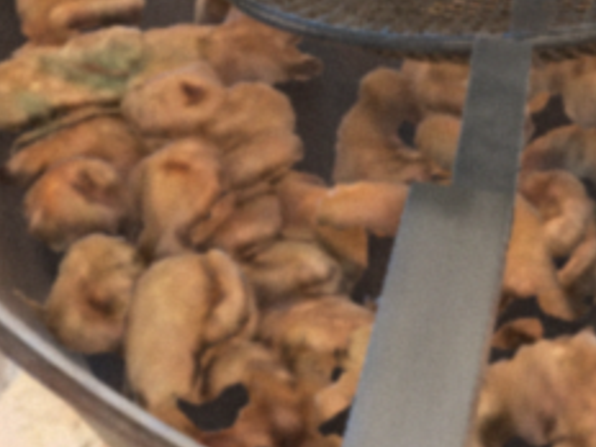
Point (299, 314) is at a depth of 48 centimeters.
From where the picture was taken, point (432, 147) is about 50 centimeters away.
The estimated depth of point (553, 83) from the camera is 51 centimeters.
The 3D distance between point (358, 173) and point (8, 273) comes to 11 centimeters.
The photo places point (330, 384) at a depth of 48 centimeters.
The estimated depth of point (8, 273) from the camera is 48 centimeters.
